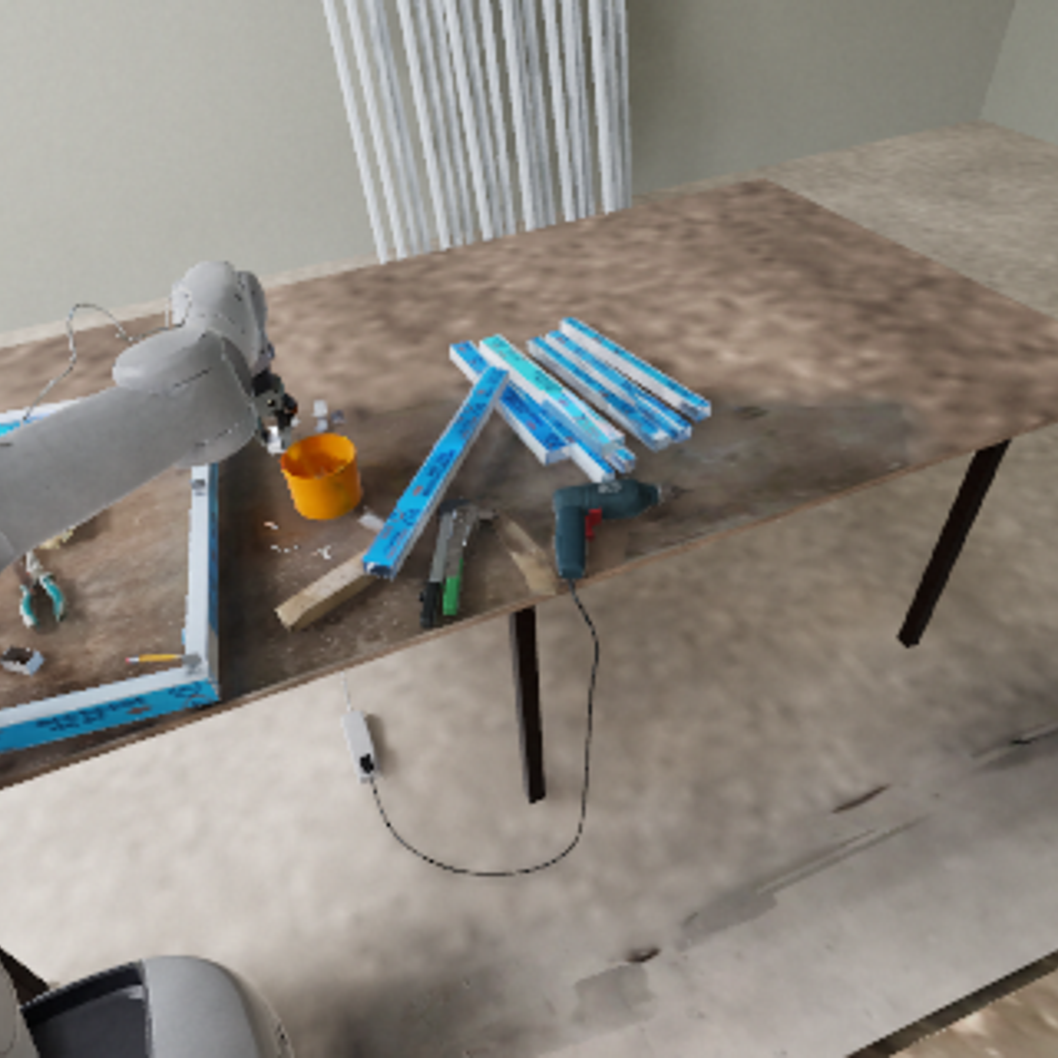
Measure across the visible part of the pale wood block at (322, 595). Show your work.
Real size ≈ 13.6 cm
Edge pixels: (281, 624), (363, 569)
Apparent size = √((363 − 281)² + (624 − 569)²) = 99 px
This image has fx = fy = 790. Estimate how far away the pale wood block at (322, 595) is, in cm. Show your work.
Distance from the camera = focal length × real size ÷ apparent size = 790 × 13.6 ÷ 99 = 108.5 cm
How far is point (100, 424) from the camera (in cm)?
66.2
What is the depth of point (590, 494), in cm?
120.1
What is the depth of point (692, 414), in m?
1.415
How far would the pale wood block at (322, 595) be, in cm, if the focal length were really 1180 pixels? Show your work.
Distance from the camera = focal length × real size ÷ apparent size = 1180 × 13.6 ÷ 99 = 162.1 cm
